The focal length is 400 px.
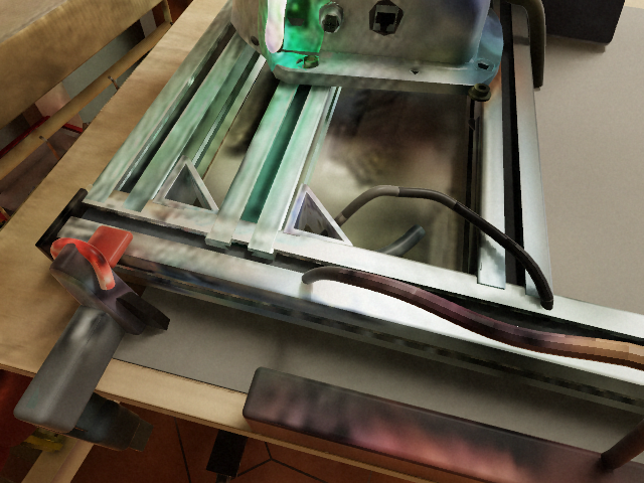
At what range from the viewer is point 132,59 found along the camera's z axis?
453mm

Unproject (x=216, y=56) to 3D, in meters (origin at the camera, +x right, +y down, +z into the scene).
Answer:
(-0.083, -0.147, 0.318)

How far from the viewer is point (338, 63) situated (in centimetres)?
29.1

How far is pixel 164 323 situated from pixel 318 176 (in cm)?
14.4

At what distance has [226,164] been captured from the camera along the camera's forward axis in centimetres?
29.4

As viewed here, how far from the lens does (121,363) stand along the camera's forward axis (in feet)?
0.700

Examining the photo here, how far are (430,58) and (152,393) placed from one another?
11.15 inches

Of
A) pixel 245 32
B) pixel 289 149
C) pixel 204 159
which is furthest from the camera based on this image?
pixel 245 32

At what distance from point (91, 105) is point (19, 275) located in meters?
1.003

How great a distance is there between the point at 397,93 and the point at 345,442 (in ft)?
0.949

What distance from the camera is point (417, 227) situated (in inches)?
9.57

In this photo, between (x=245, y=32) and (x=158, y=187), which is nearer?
(x=158, y=187)

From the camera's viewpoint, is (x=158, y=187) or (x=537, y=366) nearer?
(x=537, y=366)

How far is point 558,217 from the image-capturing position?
28.0 centimetres

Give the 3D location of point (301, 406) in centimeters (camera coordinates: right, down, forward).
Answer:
(-0.9, 6.8, 16.6)

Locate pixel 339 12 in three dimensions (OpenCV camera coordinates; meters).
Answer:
(0.012, -0.153, 0.268)

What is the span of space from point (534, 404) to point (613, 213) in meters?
0.160

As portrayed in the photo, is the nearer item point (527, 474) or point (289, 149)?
point (527, 474)

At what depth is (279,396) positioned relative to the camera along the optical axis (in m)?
0.167

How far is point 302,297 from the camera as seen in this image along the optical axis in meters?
0.200

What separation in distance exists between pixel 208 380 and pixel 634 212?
1.006 ft

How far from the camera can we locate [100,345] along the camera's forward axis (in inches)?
7.79

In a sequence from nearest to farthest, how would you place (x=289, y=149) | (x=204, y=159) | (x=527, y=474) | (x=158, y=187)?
1. (x=527, y=474)
2. (x=158, y=187)
3. (x=289, y=149)
4. (x=204, y=159)
